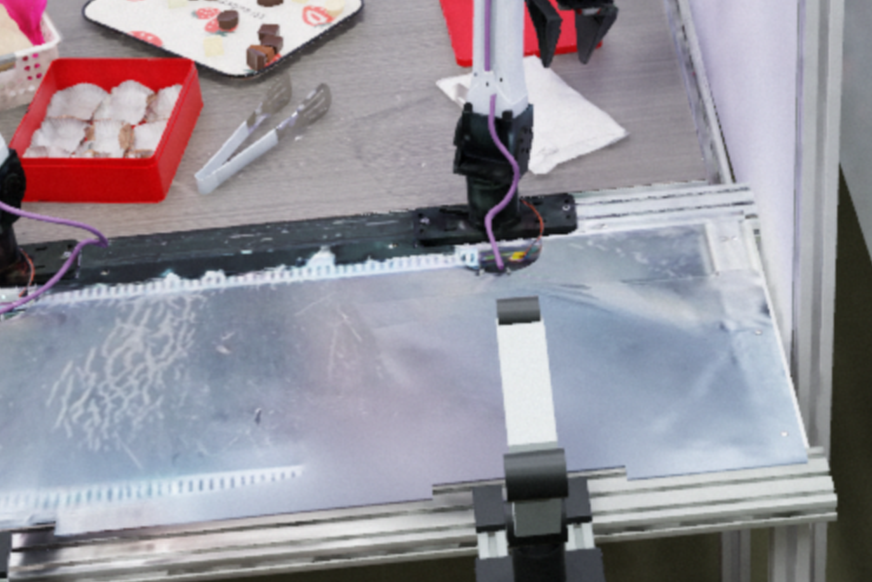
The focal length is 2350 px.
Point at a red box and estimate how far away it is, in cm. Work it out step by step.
Location: (73, 171)
Endpoints: (15, 130), (192, 130)
Apparent size = 192 - 15 = 177 px
Real size: about 22.5 cm
Distance = focal length * real size / apparent size = 2350 * 22.5 / 177 = 298.7 cm
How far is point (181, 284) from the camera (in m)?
2.820
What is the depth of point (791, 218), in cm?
259.9
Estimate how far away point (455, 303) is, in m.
2.754
